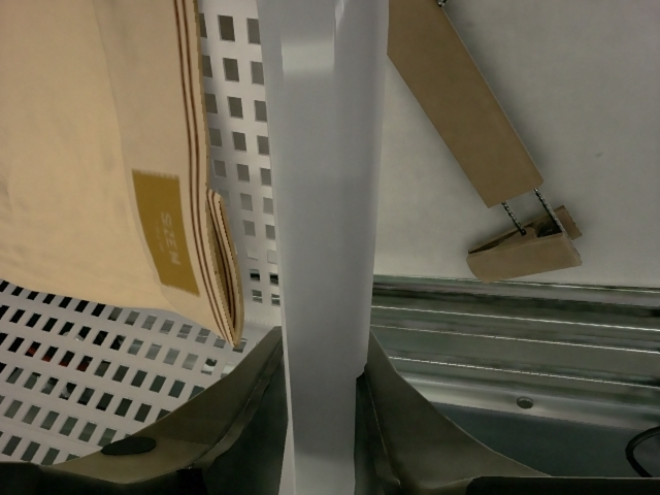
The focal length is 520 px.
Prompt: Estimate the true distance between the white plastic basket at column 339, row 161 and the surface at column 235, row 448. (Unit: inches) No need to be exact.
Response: 2 inches.

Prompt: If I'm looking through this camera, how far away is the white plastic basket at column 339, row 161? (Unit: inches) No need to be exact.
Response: 3 inches.

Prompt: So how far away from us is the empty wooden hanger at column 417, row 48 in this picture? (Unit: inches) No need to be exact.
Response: 9 inches.

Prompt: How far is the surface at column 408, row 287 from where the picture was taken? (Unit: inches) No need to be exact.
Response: 13 inches.

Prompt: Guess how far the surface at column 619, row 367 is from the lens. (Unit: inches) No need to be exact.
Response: 12 inches.

